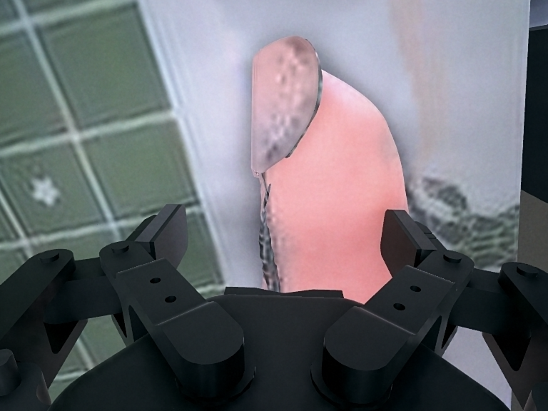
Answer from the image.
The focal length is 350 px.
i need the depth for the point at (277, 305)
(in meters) 0.084 m.
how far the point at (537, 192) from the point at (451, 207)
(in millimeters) 206 mm.
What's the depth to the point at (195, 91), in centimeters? 15.4 cm.
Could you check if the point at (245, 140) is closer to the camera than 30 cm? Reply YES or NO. YES.
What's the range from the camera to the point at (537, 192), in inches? 12.3 in.
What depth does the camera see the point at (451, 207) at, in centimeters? 17.1 cm.
